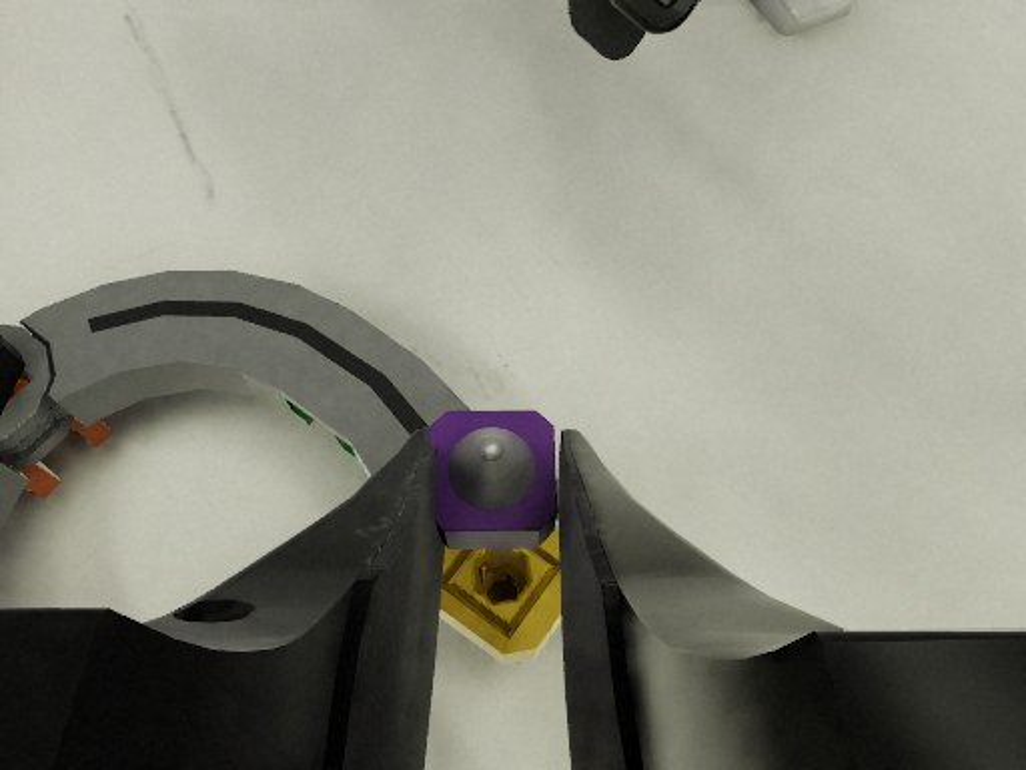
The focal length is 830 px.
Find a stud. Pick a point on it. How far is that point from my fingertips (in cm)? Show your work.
Where the fingertips would meet: at (491, 419), depth ≈ 14.3 cm
Stud: at (485, 454), depth ≈ 12.6 cm
Ahead = object depth - fingertip depth = 12.6 - 14.3 = -1.7 cm
Right of the fingertips ≈ 0.0 cm
Down from the fingertips ≈ 0.5 cm
Distance = sqrt(ahead^2 + right^2 + down^2) = sqrt((-1.7)^2 + 0.0^2 + 0.5^2) = 1.8 cm
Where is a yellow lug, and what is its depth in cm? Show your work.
Location: (483, 578)
Opposite edges: (471, 555), (532, 601)
Size in pixels = sqrt((532 - 471)^2 + (601 - 555)^2) = 76 px
Real size ≈ 1.7 cm
Depth = focal length * real size / size in pixels = 830 * 1.7 / 76 = 18.6 cm
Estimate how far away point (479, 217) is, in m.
0.282
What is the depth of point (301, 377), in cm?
20.6
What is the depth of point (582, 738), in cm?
11.1
